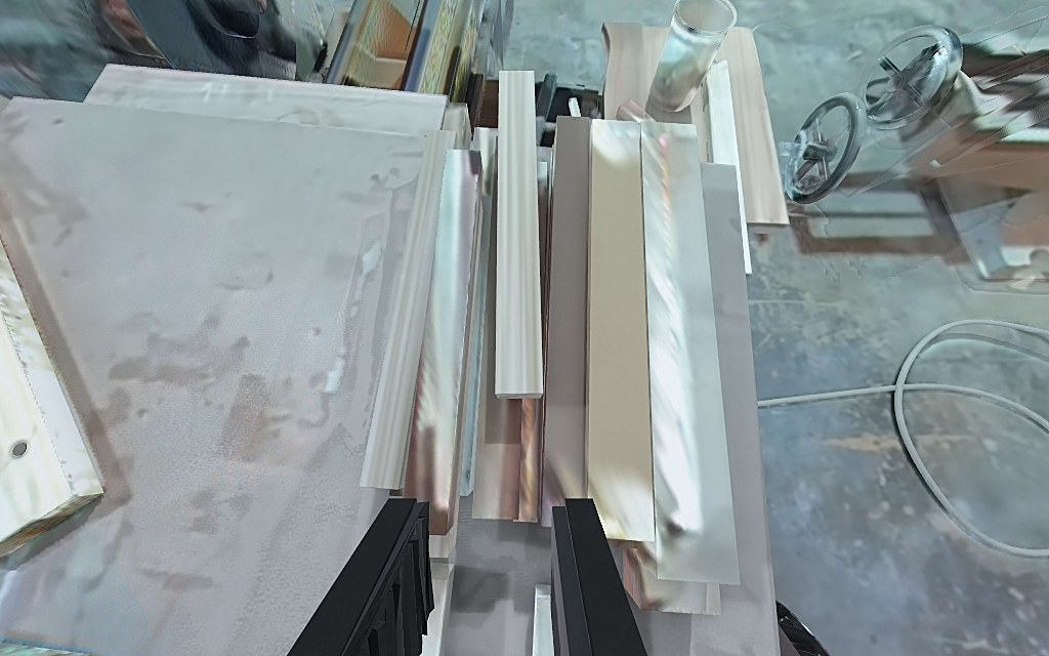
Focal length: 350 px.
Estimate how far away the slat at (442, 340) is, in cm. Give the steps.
Actual size ≈ 2.3 cm
Opposite edges: (423, 339), (469, 343)
Apparent size = √((469 - 423)² + (343 - 339)²) = 46 px
Depth = focal length · actual size / apparent size = 350 · 2.3 / 46 = 17.5 cm
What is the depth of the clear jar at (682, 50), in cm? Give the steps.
Actual size ≈ 9.6 cm
Opposite edges: (663, 45), (712, 60)
Apparent size = √((712 - 663)² + (60 - 45)²) = 51 px
Depth = focal length · actual size / apparent size = 350 · 9.6 / 51 = 65.9 cm
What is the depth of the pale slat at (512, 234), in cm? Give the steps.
Actual size ≈ 2.2 cm
Opposite edges: (497, 234), (538, 234)
Apparent size = 538 - 497 = 41 px
Depth = focal length · actual size / apparent size = 350 · 2.2 / 41 = 18.8 cm
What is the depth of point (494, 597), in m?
0.198
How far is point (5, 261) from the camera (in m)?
0.252
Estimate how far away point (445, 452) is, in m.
0.156
